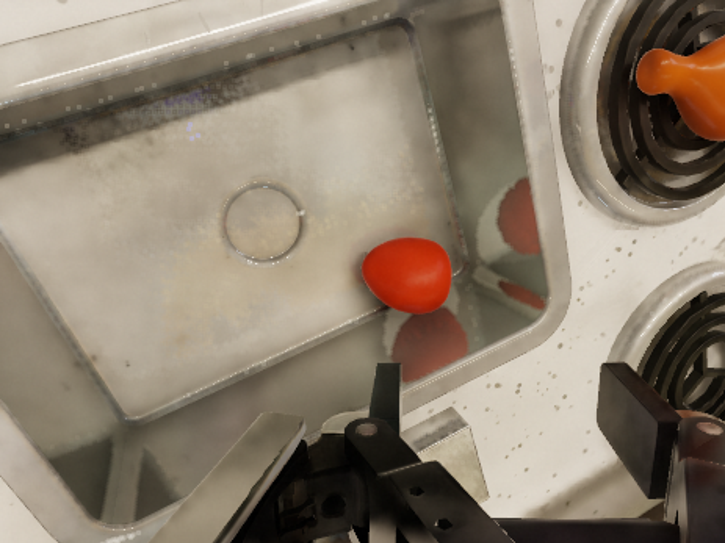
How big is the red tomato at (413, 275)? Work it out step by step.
Physical size ≈ 4.6 cm
Edge pixels: (363, 275), (450, 275)
Size in the image = 450 − 363 = 87 px
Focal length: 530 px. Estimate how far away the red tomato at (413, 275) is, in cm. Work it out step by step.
Distance = focal length × physical size / size in the image = 530 × 4.6 / 87 = 28.0 cm
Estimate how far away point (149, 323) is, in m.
0.26
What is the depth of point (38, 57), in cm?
15.8
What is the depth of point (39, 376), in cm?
21.4
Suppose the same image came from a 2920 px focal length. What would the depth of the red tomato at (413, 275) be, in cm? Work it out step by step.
Distance = focal length × physical size / size in the image = 2920 × 4.6 / 87 = 154.4 cm
